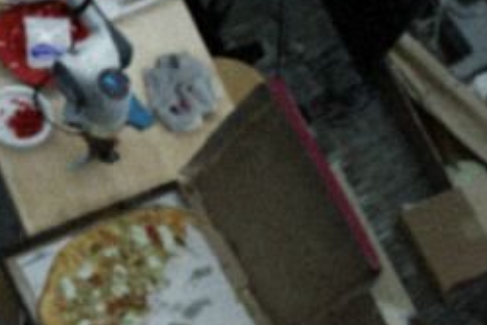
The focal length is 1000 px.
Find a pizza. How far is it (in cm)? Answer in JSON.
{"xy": [83, 318], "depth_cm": 220.4}
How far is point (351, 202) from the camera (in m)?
2.133
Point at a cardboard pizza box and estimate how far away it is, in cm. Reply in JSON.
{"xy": [302, 220], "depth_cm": 218.1}
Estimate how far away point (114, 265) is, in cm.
227.3
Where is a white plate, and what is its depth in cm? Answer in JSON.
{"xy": [4, 96], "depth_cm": 233.3}
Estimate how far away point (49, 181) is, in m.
2.314
